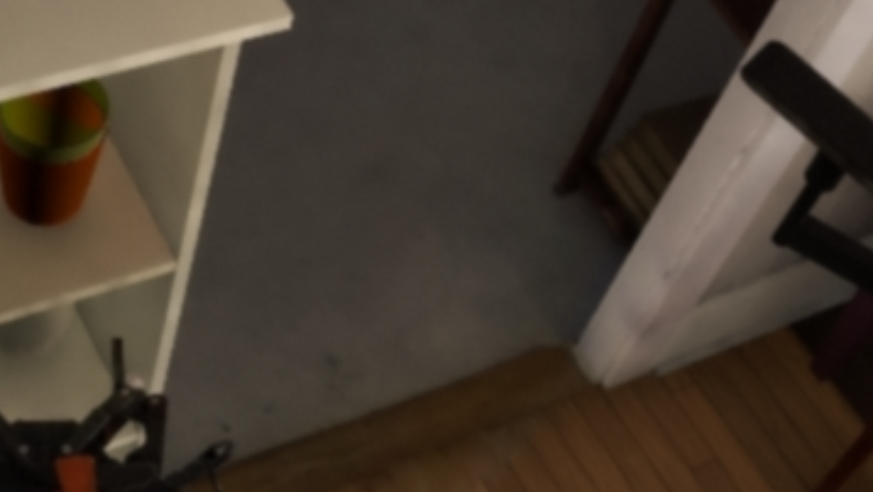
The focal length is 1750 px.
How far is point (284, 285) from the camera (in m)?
2.930
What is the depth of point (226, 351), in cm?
283.5
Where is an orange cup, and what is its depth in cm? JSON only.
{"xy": [45, 204], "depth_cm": 121.0}
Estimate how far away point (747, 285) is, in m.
2.892
